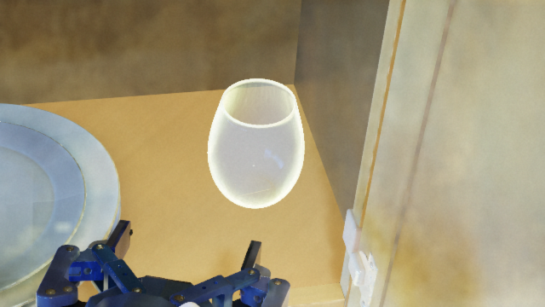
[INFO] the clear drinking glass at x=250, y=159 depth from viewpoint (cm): 72.3
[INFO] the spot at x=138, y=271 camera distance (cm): 71.9
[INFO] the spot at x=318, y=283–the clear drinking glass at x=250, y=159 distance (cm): 12.2
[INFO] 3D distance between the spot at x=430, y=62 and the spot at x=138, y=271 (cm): 35.5
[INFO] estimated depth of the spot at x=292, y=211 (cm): 78.4
